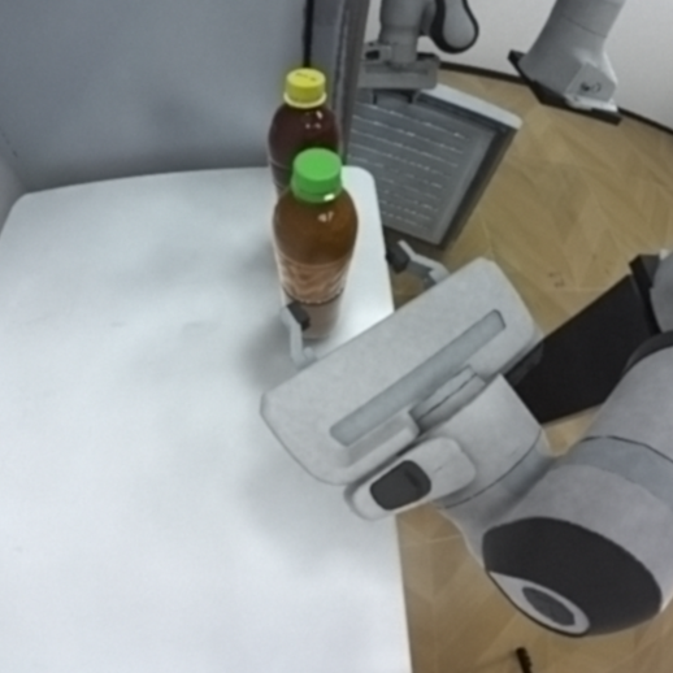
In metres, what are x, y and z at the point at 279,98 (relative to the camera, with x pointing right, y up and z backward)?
(-0.076, 0.294, -0.399)

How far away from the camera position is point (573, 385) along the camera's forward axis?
19.22 inches

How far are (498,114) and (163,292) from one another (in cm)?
84.5

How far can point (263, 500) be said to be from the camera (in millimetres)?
334

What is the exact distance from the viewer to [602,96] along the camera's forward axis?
0.47 m

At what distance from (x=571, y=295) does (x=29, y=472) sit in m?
1.67

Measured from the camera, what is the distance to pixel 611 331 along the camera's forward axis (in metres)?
0.40

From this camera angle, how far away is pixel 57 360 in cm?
36.2

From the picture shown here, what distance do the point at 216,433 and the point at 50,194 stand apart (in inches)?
18.55

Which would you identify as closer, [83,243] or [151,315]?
[151,315]

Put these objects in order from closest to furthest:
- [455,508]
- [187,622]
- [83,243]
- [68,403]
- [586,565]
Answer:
[586,565]
[455,508]
[187,622]
[68,403]
[83,243]

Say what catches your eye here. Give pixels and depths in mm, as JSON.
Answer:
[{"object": "folding stand", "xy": [524, 660], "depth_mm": 759}, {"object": "brown drink bottle", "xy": [322, 242], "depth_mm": 235}]

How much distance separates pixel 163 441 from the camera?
1.133 feet

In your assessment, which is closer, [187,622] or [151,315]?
[187,622]

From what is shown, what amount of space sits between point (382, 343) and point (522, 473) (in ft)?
0.38

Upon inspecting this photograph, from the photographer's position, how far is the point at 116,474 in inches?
12.87

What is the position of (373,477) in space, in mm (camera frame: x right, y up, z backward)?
(19, -77, -195)

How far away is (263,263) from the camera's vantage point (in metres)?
0.43
